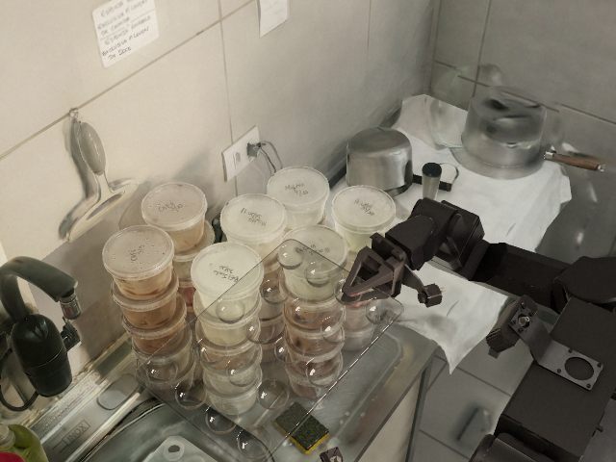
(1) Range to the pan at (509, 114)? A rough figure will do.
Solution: 2.0 m
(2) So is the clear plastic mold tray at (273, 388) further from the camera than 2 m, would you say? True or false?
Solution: False
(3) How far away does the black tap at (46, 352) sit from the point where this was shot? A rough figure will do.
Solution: 1.2 m
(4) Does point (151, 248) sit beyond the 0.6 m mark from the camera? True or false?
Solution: True
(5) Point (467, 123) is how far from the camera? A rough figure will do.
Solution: 2.1 m
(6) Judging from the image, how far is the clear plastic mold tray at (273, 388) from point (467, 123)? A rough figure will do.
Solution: 1.3 m
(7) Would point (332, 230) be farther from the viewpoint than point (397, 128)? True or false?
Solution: False
